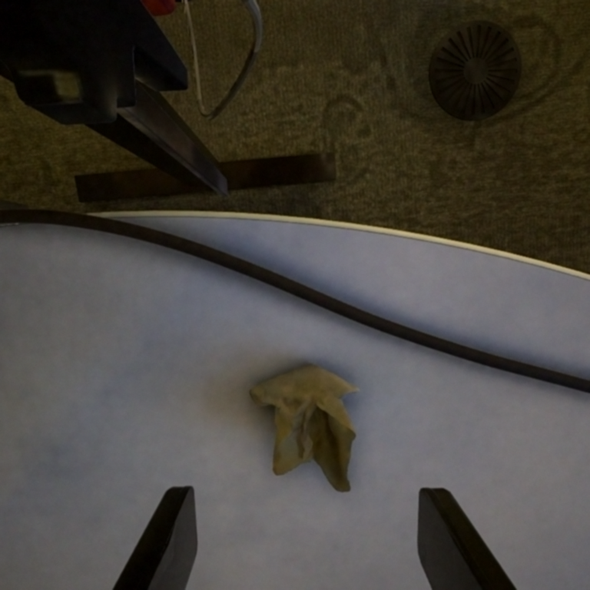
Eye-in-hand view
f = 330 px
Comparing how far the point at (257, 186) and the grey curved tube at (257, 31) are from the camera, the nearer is the grey curved tube at (257, 31).
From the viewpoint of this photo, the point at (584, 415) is 16.3 cm away.
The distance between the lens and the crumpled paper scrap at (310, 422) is 14.4 cm.
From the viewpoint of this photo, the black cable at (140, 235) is 13.9 cm away.
